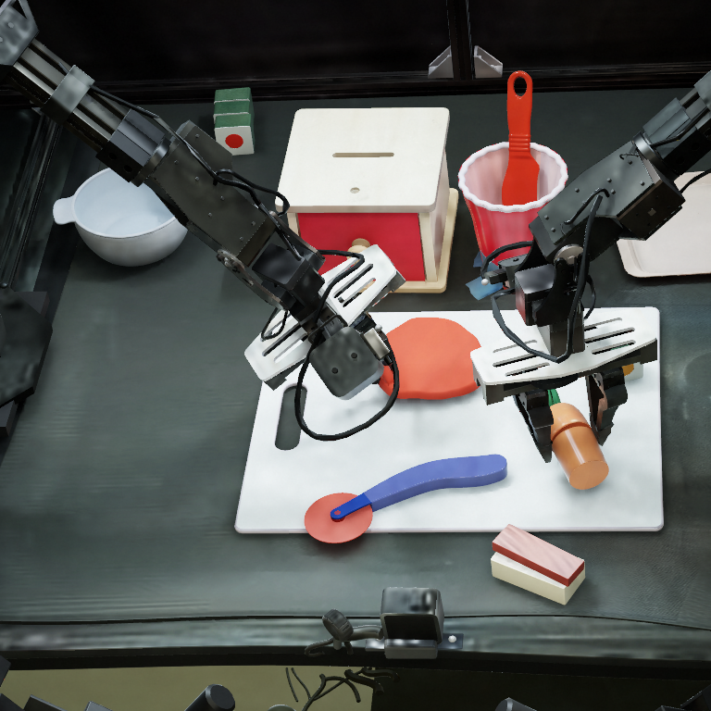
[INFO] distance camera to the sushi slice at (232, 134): 2.30m
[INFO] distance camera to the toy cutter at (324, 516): 1.92m
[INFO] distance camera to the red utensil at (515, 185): 2.11m
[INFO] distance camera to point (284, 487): 1.96m
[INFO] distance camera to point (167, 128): 1.82m
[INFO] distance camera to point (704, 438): 1.96m
